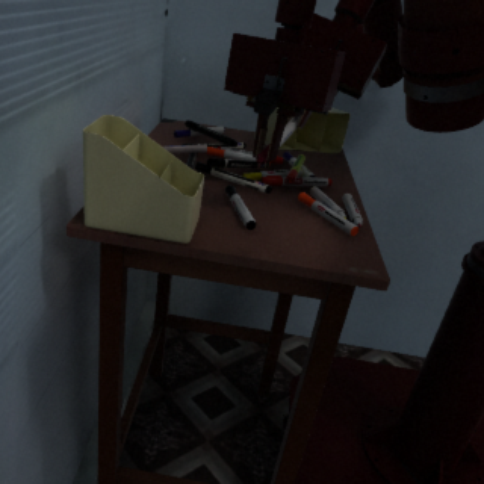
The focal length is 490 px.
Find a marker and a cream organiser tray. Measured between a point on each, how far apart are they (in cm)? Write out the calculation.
Marker: at (354, 230), depth: about 72.1 cm
Cream organiser tray: at (138, 174), depth: about 60.9 cm
Difference in the image plane: about 31.2 cm
Depth difference = 72.1 - 60.9 = 11.2 cm
Distance = sqrt(difference in the image plane^2 + depth difference^2) = sqrt(31.2^2 + 11.2^2) = 33.1 cm
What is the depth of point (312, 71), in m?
0.608
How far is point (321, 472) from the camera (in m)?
0.988
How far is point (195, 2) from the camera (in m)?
1.273
